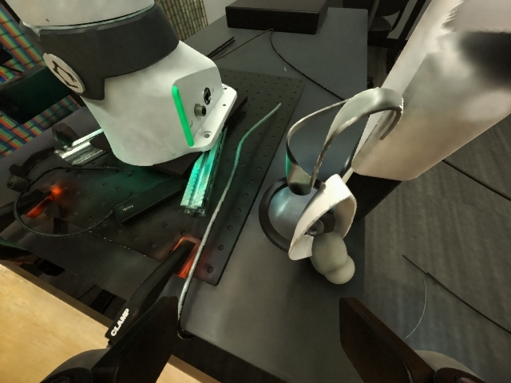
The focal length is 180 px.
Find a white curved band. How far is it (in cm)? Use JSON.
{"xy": [326, 225], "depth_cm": 16.2}
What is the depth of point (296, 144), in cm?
31.8
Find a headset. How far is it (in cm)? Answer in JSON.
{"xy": [458, 53], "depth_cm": 7.7}
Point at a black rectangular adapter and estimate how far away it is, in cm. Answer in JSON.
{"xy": [133, 204], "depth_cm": 23.0}
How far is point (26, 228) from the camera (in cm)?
20.0
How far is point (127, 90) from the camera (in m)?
0.18
